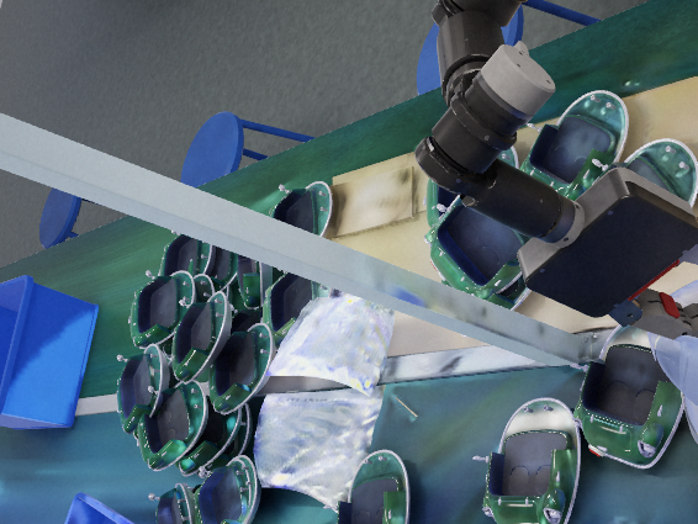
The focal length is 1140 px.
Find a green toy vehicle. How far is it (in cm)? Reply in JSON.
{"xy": [154, 438], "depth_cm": 206.1}
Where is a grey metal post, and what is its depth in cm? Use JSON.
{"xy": [408, 287], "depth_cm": 132.0}
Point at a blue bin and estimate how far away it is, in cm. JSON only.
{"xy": [45, 328], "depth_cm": 272.5}
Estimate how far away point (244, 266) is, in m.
2.170
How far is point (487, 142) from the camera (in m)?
0.956
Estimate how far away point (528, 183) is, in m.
1.025
